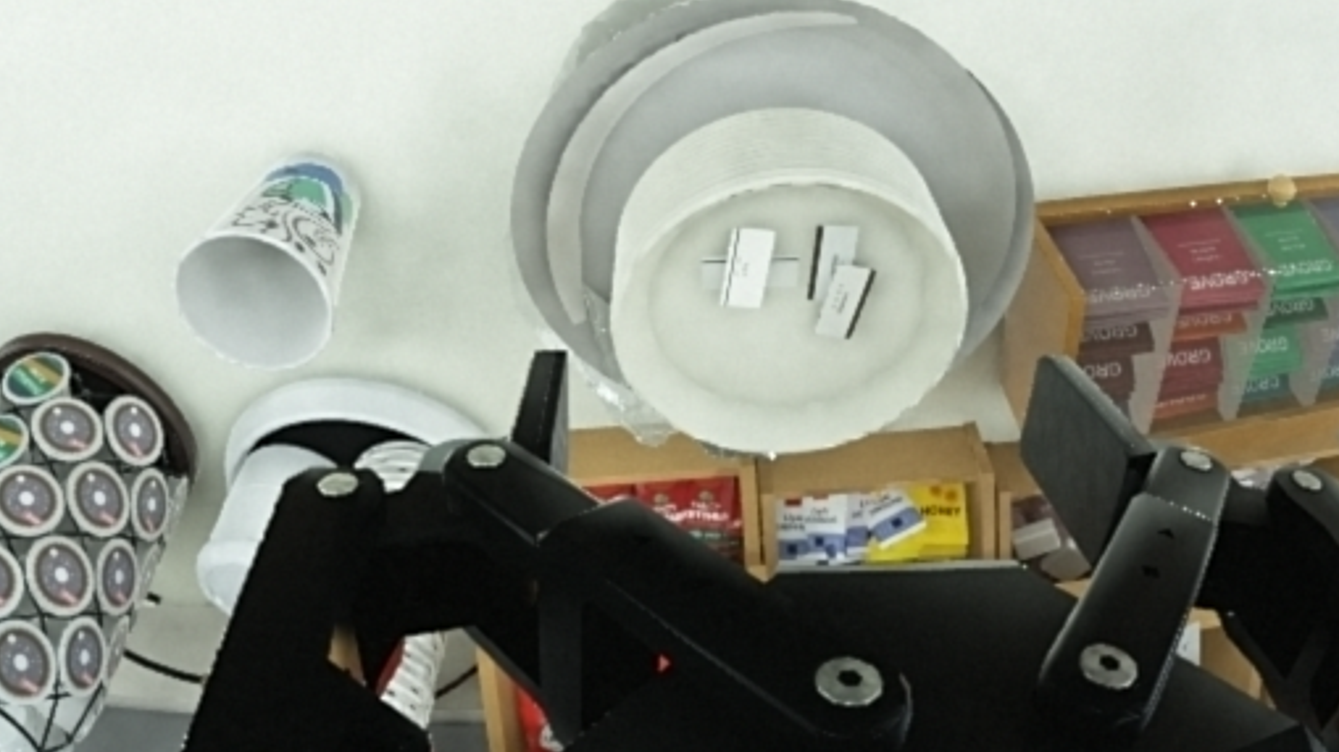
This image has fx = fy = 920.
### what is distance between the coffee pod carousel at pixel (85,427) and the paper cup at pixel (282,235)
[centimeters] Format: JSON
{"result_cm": 25.0}

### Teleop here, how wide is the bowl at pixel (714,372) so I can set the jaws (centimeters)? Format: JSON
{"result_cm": 14.3}

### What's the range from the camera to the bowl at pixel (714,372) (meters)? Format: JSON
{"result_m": 0.413}

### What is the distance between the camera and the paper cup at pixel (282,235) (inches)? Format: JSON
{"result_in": 16.4}

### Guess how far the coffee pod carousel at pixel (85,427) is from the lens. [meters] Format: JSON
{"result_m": 0.550}

